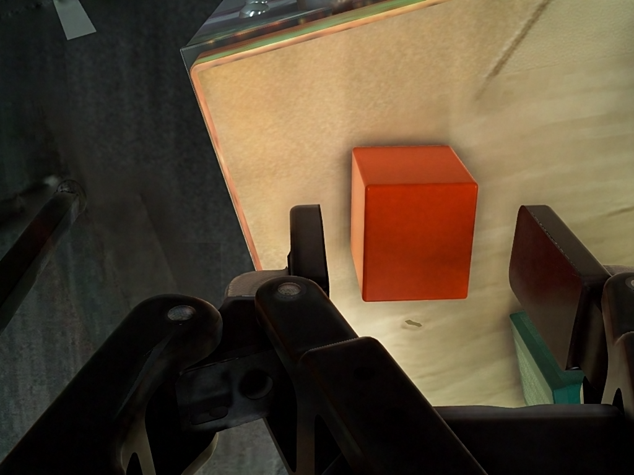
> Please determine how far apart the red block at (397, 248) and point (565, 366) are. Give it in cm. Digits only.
5.0
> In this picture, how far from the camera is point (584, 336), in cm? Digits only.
13.2
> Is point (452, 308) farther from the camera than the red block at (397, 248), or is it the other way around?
point (452, 308)
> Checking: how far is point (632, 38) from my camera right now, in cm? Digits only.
18.4
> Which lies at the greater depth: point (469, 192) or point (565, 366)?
point (469, 192)
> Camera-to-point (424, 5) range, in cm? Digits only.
17.8
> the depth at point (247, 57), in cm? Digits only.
18.2
